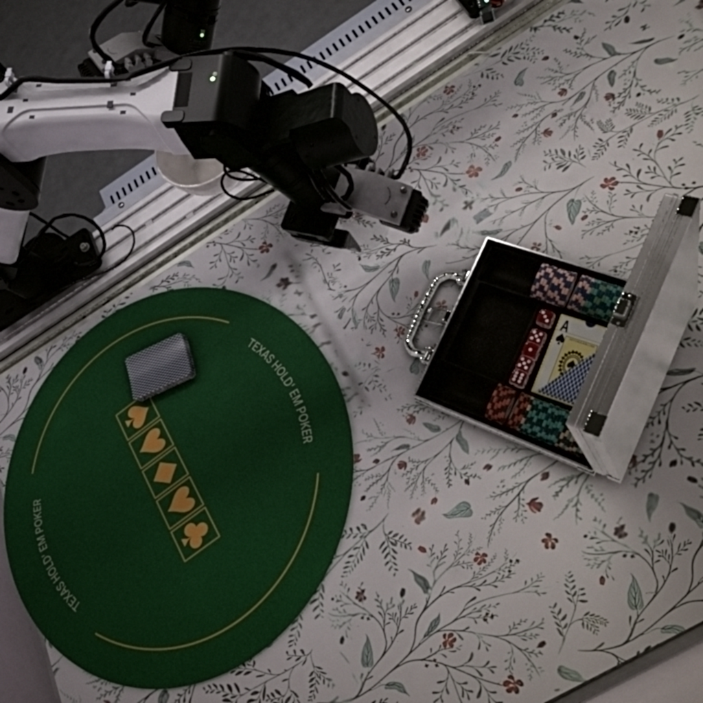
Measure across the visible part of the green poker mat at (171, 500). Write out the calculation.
True size ≈ 49.6 cm
Edge pixels: (86, 672), (270, 304)
Size in pixels = √((270 − 86)² + (672 − 304)²) = 411 px
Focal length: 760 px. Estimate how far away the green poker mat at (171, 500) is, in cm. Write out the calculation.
Depth = focal length × true size / size in pixels = 760 × 49.6 / 411 = 91.7 cm
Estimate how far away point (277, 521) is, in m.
0.879
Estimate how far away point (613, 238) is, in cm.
84.9
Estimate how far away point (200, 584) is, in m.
0.888
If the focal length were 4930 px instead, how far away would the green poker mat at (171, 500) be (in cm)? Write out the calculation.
Depth = focal length × true size / size in pixels = 4930 × 49.6 / 411 = 595.0 cm
